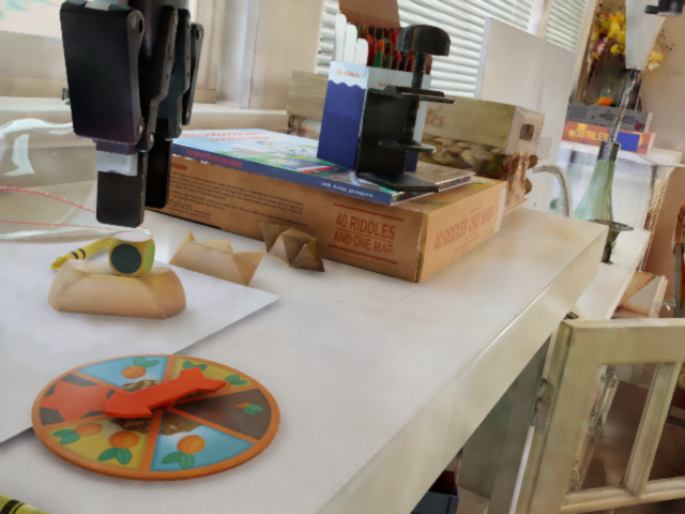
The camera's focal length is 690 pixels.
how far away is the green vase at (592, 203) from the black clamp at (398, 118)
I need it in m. 1.279 m.
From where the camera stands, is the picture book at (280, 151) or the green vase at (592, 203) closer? The picture book.
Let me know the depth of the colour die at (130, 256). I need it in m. 0.360 m.
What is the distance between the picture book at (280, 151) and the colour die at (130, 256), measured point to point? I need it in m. 0.284 m.
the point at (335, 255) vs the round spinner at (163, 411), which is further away The point at (335, 255).
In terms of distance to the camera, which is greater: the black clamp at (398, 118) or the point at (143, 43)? The black clamp at (398, 118).
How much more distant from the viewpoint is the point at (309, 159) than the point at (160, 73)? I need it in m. 0.283 m.
